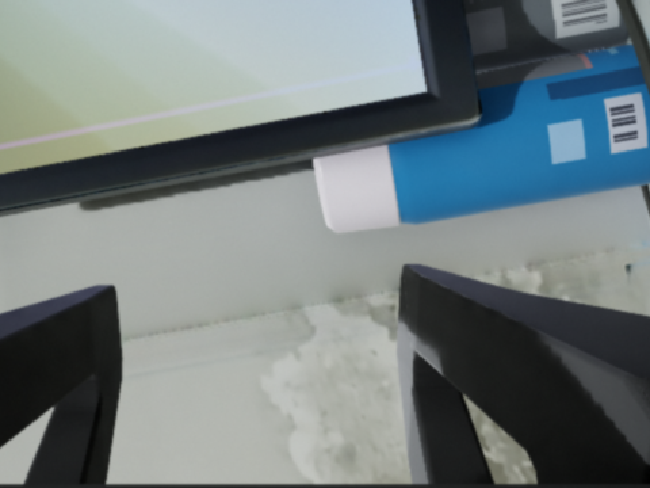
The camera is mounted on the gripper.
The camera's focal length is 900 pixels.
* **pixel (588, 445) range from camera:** 2.3 in.
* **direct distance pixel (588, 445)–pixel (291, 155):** 14.7 in.
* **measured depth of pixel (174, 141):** 17.0 in.
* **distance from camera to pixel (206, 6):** 17.4 in.
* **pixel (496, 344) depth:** 3.0 in.
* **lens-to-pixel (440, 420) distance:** 4.4 in.
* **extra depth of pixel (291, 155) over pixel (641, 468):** 14.7 in.
